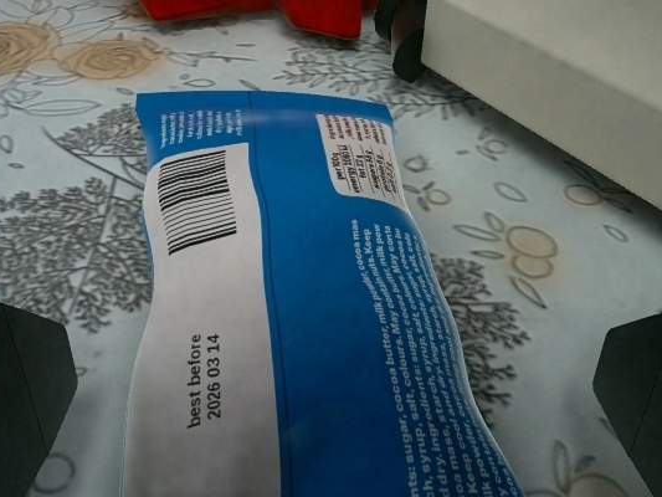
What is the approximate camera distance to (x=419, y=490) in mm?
83

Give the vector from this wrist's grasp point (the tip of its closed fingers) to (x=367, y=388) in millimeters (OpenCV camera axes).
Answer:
(3, 10, -2)

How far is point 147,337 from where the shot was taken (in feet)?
0.341

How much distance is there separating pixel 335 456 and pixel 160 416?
0.085 feet

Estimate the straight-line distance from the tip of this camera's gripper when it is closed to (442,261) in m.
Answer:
0.054

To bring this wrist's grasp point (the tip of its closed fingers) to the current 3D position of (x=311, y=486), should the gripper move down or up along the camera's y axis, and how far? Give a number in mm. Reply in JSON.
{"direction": "down", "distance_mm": 22}

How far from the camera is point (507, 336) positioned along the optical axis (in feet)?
0.411

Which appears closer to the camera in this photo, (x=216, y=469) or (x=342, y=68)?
(x=216, y=469)

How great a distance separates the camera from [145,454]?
8.8 centimetres

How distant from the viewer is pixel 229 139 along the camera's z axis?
0.440 feet

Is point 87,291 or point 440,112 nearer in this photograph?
point 87,291

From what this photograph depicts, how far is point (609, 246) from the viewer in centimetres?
14.5

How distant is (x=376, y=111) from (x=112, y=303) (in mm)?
86

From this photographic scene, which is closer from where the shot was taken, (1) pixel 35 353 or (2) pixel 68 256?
(1) pixel 35 353

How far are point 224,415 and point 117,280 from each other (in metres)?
0.057

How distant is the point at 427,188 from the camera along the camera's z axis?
0.159 meters

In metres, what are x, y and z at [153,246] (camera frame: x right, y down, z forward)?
(-0.034, 0.000, 0.121)

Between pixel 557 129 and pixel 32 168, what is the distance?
0.131m

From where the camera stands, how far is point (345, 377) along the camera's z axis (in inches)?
3.58

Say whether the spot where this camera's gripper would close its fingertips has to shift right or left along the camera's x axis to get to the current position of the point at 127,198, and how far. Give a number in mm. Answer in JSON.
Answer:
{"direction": "left", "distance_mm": 51}

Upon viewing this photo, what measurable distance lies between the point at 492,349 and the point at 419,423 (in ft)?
0.128

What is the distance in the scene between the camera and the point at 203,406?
0.295 feet

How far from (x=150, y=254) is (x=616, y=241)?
103mm

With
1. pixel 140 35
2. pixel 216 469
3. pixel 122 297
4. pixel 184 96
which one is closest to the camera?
pixel 216 469

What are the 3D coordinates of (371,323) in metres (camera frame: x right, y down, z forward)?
(0.006, 0.012, 0.098)

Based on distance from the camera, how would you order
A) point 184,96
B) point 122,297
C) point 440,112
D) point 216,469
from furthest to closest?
1. point 440,112
2. point 184,96
3. point 122,297
4. point 216,469

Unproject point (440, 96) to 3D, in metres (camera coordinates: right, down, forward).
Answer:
(0.033, -0.046, 0.192)
